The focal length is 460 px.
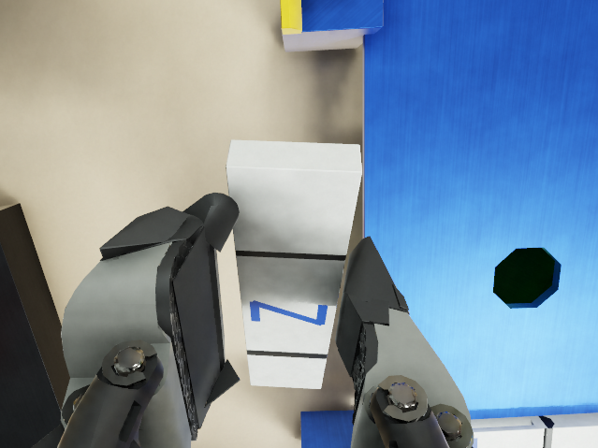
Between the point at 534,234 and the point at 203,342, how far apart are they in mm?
154

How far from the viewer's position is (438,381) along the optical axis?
0.309 feet

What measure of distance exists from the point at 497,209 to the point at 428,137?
43 mm

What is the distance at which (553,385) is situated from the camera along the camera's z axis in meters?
0.22

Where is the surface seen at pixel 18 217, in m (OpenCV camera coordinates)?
(-0.149, -0.003, 0.239)

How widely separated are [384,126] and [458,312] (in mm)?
89

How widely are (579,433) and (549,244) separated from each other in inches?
3.56

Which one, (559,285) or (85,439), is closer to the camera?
(85,439)

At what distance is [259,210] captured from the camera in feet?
0.34

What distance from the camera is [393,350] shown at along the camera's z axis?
0.324 feet

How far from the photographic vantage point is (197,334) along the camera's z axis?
0.10 m

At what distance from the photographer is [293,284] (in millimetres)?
127

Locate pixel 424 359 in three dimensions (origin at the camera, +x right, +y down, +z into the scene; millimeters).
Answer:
(26, 29, 98)

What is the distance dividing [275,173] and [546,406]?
0.654 ft

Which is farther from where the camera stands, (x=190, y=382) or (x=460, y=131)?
(x=460, y=131)

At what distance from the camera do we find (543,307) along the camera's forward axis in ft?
0.68

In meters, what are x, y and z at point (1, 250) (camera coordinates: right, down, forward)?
(-0.148, 0.013, 0.223)

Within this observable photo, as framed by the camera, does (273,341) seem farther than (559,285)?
No

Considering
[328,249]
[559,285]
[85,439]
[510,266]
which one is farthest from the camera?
[510,266]

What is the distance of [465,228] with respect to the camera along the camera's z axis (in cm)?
19.9

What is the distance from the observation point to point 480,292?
20.6 centimetres

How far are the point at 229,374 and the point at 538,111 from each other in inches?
6.07

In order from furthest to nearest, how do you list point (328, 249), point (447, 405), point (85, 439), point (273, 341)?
point (273, 341)
point (328, 249)
point (447, 405)
point (85, 439)
